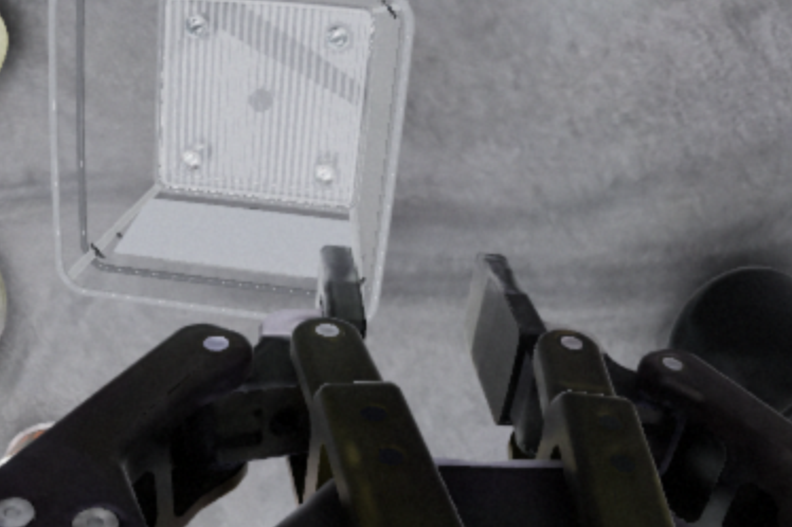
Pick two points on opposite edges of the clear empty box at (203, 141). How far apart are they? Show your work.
True size ~ 10.2 cm
Endpoints: (48, 130), (397, 156)
Size in the image = sqrt((397 - 48)**2 + (156 - 130)**2) = 350 px
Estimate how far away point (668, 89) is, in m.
0.27
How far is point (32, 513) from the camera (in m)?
0.08
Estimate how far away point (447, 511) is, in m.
0.08
